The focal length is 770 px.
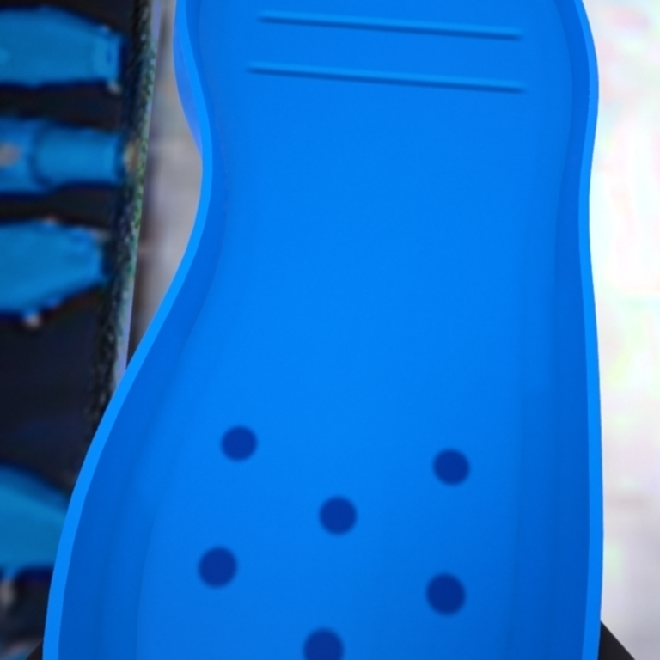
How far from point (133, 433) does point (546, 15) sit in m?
0.13

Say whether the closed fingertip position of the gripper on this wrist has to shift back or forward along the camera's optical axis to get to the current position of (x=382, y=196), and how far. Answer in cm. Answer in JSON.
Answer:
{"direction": "forward", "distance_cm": 2.1}

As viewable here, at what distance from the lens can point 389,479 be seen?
0.12 metres

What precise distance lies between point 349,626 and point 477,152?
92 mm

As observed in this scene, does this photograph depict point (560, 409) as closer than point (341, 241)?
Yes

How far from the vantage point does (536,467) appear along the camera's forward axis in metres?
0.11

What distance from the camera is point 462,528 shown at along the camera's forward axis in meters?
0.11

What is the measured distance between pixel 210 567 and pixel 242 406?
0.080 ft

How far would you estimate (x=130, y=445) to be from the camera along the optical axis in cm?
11.1

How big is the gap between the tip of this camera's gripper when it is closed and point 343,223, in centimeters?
6.8

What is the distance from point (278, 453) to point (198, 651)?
0.03m

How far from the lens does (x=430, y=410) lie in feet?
0.40

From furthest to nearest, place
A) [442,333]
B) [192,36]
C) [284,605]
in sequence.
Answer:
1. [192,36]
2. [442,333]
3. [284,605]

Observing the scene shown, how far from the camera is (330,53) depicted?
0.17 metres

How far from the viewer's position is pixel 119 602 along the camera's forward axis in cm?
10.5

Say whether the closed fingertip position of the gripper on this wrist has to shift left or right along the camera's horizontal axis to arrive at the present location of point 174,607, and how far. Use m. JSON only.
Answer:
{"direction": "left", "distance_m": 0.021}

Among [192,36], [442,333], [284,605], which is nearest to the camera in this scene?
[284,605]

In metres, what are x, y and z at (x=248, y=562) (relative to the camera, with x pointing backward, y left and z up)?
(-0.110, 0.012, -0.033)

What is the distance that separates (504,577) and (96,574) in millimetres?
56

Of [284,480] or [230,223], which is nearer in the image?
[284,480]

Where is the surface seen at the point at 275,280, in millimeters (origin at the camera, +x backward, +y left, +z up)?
(-133, 9, 9)

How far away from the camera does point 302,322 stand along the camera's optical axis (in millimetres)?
129

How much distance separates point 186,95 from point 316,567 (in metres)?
0.10

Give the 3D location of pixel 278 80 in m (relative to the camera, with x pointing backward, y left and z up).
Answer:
(-0.162, 0.011, 0.052)

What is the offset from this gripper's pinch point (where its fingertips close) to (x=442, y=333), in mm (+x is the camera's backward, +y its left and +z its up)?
(-5, -19, 45)

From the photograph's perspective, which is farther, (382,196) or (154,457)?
(382,196)

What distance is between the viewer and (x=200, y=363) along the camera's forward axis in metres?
0.12
